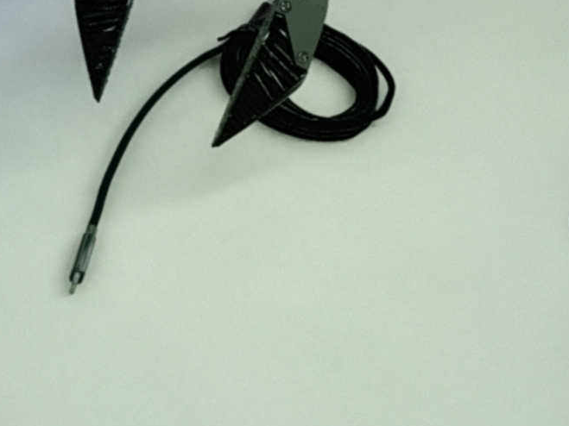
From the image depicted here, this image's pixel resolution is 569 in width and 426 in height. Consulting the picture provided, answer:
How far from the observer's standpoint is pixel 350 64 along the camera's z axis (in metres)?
0.765

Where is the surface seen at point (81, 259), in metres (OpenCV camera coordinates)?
(-0.095, 0.022, 0.591)

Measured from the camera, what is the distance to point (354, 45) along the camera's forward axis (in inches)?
30.36

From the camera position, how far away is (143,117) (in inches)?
26.47

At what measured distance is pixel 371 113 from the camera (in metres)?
0.737

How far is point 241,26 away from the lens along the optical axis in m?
0.751

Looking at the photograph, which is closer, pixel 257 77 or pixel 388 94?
pixel 257 77

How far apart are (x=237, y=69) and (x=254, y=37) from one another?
3.6 cm

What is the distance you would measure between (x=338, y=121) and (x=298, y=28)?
0.449 ft

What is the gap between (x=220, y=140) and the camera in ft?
1.946

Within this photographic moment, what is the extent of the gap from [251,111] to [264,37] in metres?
0.035

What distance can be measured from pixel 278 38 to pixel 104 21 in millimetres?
82

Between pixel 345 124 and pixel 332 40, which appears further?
pixel 332 40

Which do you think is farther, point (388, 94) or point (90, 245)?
point (388, 94)

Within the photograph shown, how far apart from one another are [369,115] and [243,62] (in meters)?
0.080

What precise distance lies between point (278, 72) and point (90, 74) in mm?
87

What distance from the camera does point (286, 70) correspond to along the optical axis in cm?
59.2

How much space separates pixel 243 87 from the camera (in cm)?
58.9

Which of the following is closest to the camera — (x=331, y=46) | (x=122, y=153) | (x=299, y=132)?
(x=122, y=153)

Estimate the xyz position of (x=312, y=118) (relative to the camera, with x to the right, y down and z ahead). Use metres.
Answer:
(0.016, -0.054, 0.719)

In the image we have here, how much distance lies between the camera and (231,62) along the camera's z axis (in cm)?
72.2

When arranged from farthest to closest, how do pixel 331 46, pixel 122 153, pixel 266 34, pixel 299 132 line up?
pixel 331 46 → pixel 299 132 → pixel 122 153 → pixel 266 34

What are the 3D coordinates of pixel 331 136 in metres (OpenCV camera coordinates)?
(0.027, -0.044, 0.726)
